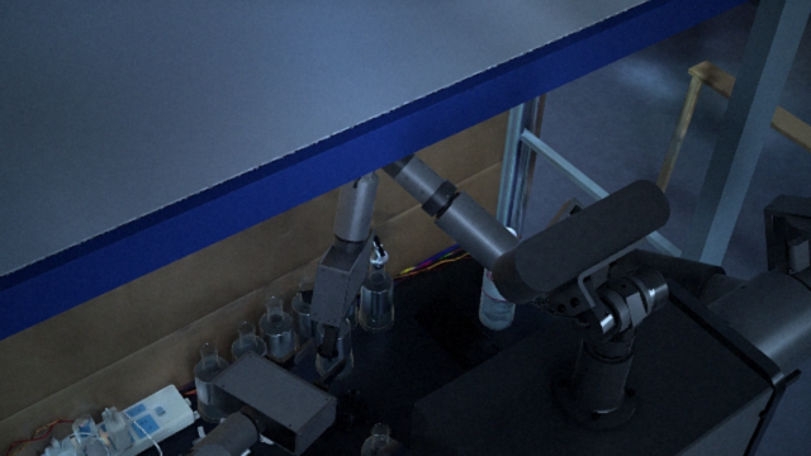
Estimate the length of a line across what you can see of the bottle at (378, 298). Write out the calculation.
True span: about 5.6 cm
Endpoints: (359, 298), (392, 298)
Span in the image = 392 - 359 = 33 px
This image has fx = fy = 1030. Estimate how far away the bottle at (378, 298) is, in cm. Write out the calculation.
Depth = focal length * true span / span in the image = 1030 * 5.6 / 33 = 174.8 cm
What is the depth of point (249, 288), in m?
1.670
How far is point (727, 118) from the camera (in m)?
1.400
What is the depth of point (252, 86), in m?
0.991
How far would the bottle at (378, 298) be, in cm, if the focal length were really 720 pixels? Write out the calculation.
Depth = focal length * true span / span in the image = 720 * 5.6 / 33 = 122.2 cm
